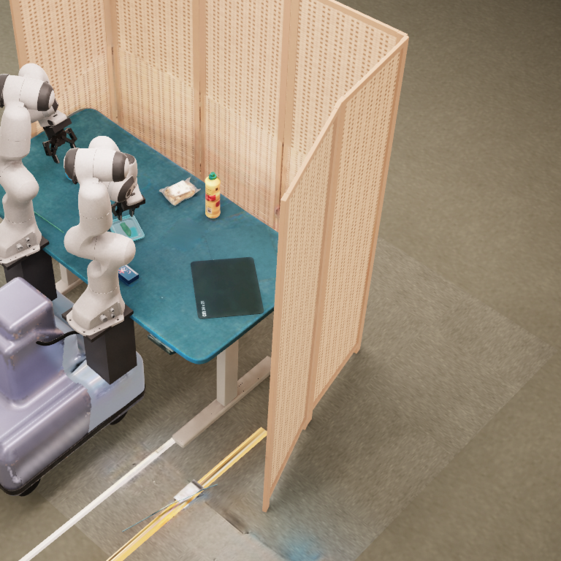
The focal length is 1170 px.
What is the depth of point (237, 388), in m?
4.981
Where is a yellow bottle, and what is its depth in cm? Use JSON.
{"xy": [213, 200], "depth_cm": 465.0}
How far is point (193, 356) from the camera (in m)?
4.243
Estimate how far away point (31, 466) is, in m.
4.462
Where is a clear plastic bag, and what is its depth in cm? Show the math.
Location: (186, 191)
Edge pixels: (165, 198), (192, 184)
Size in the image = √((192 - 165)² + (198 - 184)²) = 30 px
True size ≈ 12.9 cm
Distance = focal length · true size / size in the image = 1170 · 12.9 / 30 = 503.1 cm
